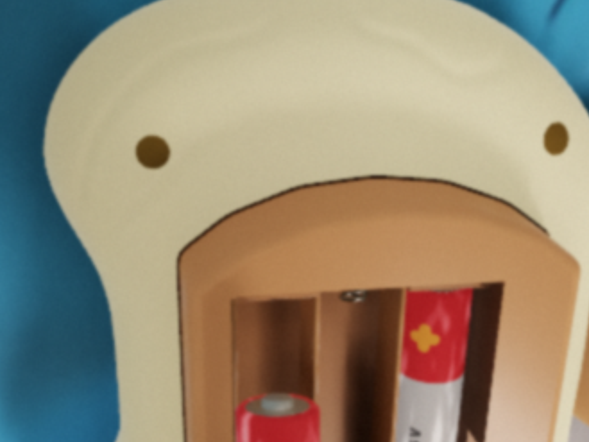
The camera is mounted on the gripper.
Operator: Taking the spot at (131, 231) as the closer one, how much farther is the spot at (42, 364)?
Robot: around 4.3cm
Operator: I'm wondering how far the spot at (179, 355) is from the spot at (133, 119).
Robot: around 3.6cm
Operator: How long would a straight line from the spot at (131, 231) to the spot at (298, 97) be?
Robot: around 3.0cm
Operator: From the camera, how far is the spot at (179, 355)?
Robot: around 11.8cm
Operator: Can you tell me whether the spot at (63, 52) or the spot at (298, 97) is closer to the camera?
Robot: the spot at (298, 97)
